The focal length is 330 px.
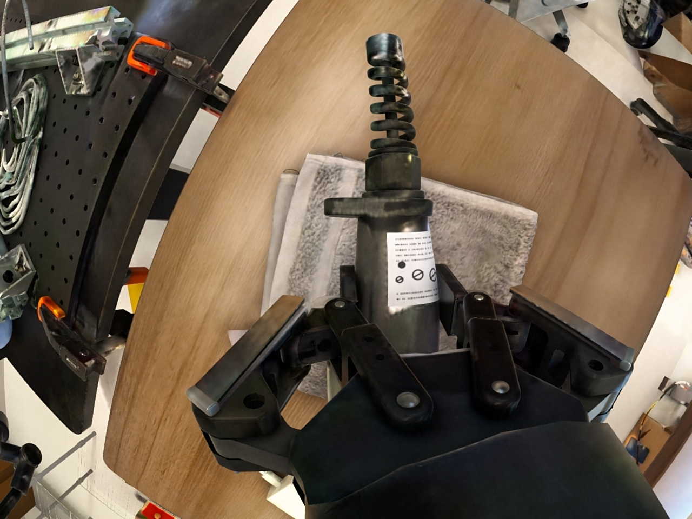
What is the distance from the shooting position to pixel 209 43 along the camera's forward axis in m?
0.225

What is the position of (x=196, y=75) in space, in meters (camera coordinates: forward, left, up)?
(0.185, 0.101, 0.124)

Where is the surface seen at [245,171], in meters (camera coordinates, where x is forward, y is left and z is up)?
(0.239, 0.077, 0.067)

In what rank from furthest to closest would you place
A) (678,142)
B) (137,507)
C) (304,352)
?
(137,507)
(678,142)
(304,352)

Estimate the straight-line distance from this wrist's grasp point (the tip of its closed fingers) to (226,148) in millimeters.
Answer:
166

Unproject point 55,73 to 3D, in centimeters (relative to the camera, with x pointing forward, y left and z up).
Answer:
(22.3, 31.5, 20.2)

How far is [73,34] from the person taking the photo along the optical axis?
176 mm

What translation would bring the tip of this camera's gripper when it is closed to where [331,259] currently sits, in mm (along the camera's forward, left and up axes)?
(46, 34, 10)

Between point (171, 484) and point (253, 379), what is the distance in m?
0.329

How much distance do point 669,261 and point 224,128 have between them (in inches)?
17.27

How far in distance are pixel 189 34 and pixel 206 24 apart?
0.018 metres

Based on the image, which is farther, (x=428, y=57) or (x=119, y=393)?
(x=119, y=393)

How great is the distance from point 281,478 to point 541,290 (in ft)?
0.933

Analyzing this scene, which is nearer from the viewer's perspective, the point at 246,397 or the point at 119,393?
the point at 246,397

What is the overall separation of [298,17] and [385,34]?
0.459ft

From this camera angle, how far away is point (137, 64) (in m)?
0.208

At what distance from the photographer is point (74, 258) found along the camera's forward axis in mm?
237

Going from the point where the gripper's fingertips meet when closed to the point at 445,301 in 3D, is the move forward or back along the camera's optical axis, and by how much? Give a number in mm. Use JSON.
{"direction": "back", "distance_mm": 26}

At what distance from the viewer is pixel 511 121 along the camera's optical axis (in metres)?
0.225

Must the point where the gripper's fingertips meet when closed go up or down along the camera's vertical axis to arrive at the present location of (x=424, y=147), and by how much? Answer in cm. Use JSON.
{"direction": "up", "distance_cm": 9.3}

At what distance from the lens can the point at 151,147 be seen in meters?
0.236

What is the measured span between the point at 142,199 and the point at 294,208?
0.142 metres

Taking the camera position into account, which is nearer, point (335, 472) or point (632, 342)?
point (335, 472)

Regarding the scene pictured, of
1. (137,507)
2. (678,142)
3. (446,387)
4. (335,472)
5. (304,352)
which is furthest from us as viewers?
(137,507)

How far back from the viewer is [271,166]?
0.238 m

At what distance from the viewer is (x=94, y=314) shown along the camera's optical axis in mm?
253

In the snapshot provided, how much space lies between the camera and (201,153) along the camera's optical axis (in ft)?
0.785
